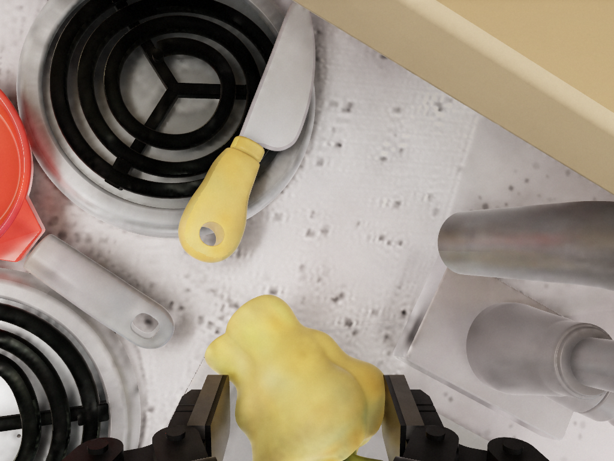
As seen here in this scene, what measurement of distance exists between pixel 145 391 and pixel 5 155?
12.0cm

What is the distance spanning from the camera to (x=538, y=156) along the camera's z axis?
0.312 meters

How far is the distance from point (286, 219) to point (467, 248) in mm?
138

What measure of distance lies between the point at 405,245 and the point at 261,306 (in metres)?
0.117

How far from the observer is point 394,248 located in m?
0.290

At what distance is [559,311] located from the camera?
30.5 centimetres

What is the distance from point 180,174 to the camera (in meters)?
0.255

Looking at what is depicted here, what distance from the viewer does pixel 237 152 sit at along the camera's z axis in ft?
0.809

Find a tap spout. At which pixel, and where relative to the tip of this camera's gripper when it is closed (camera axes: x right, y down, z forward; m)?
(517,240), offset (0.049, -0.056, -0.057)

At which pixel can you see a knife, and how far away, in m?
[287,116], 0.261 m

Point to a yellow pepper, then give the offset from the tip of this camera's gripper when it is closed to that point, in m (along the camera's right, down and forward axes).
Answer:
[307, 394], offset (0.000, -0.010, -0.021)

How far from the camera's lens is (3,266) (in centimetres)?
25.4

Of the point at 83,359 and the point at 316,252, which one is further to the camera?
the point at 316,252

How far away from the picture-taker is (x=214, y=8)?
0.868ft

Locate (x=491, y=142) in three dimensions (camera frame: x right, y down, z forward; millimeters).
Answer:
(98, -47, 307)

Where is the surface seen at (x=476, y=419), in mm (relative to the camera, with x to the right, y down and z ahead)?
(85, 95, 290)

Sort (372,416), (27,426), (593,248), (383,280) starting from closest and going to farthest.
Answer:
(593,248) < (372,416) < (27,426) < (383,280)

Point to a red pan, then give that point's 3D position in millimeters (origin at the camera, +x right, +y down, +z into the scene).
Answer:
[108,302], at (-79, 29, 229)

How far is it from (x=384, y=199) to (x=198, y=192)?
0.099 m

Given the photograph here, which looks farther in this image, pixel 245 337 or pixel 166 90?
pixel 166 90

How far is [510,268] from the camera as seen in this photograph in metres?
0.140
